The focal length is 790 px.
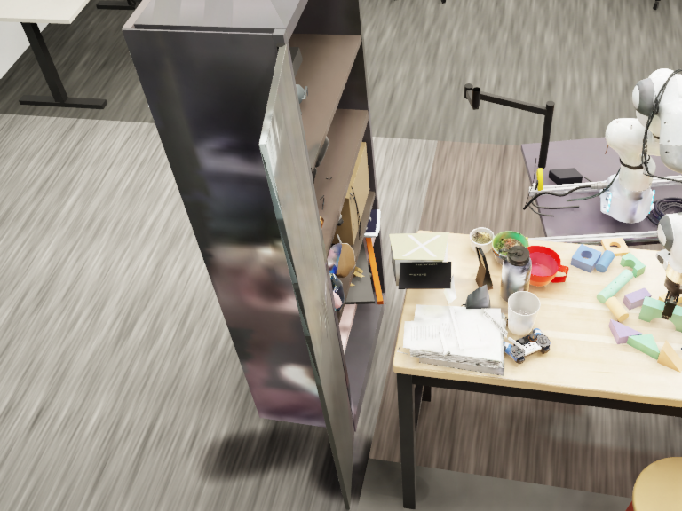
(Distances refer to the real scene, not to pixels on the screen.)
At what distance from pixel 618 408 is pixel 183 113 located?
158.8 cm

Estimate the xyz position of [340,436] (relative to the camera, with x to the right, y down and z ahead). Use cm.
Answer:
(-0.2, 67.4, 294.2)

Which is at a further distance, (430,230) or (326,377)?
(430,230)

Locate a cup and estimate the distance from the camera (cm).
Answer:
[520, 324], 246.3 cm

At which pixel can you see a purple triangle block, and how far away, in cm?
(616, 327), 246.2 cm

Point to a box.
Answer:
(425, 253)

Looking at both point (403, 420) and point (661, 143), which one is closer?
point (661, 143)

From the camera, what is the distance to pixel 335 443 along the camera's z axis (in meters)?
2.783

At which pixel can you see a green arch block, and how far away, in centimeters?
(651,310), 247.1 centimeters

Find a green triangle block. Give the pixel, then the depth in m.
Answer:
(648,345), 2.409 m

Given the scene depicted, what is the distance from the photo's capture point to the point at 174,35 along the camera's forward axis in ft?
6.797

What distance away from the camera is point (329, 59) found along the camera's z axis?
2.783 metres

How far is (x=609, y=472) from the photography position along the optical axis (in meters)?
3.274

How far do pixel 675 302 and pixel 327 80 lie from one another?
1325mm

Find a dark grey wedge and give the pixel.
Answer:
(479, 302)

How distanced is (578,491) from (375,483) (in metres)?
0.836

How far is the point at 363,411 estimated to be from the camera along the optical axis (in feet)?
11.783

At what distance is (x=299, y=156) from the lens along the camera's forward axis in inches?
85.56

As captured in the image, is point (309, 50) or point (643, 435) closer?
point (309, 50)

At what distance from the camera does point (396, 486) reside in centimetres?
332.4

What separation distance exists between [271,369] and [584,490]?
1.378m

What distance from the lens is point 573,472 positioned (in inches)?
129.51

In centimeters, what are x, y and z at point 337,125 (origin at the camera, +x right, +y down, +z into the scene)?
(-1.6, -50.8, 307.9)
